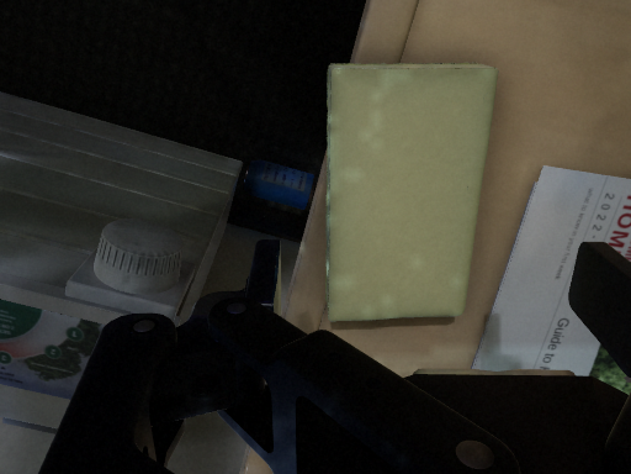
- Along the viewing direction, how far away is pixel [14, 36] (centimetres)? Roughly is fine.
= 87
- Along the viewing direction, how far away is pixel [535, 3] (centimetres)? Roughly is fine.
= 22
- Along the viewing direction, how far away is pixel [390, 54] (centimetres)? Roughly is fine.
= 22
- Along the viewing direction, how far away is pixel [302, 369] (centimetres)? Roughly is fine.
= 9
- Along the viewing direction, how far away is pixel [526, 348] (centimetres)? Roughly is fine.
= 28
